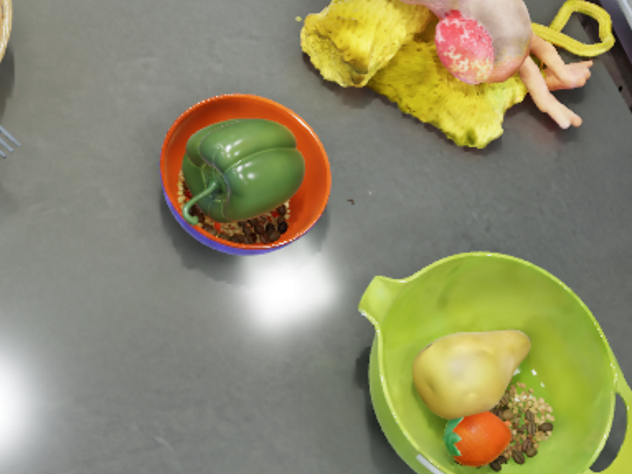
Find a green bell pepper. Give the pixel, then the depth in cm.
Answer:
(256, 152), 84.6 cm

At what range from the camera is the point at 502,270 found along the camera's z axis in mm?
879

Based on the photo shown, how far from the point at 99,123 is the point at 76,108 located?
22 mm

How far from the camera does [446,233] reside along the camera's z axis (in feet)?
3.171

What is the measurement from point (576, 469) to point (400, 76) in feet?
1.217

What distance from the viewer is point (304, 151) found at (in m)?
0.930

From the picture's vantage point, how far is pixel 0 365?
825 mm

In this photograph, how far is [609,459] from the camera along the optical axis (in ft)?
3.009

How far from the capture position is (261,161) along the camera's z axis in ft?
2.768

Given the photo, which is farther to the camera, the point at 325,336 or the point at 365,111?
the point at 365,111

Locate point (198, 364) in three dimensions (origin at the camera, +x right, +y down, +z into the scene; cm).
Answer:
(-8.9, 9.6, 86.3)

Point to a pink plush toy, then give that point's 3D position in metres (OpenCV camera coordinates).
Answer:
(490, 22), at (0.149, -0.182, 0.958)

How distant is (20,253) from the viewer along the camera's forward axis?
2.833ft

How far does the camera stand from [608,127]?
3.475ft

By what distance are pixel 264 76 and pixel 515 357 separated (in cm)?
32.6

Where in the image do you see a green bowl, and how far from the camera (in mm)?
(502, 301), 906 mm

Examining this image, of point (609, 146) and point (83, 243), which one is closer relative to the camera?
point (83, 243)

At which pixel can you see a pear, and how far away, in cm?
(459, 359), 84.1 cm

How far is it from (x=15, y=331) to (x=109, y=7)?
0.303 meters

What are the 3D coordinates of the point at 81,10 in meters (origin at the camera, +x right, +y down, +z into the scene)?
(-0.200, -0.193, 0.966)

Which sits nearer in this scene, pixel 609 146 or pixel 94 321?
pixel 94 321
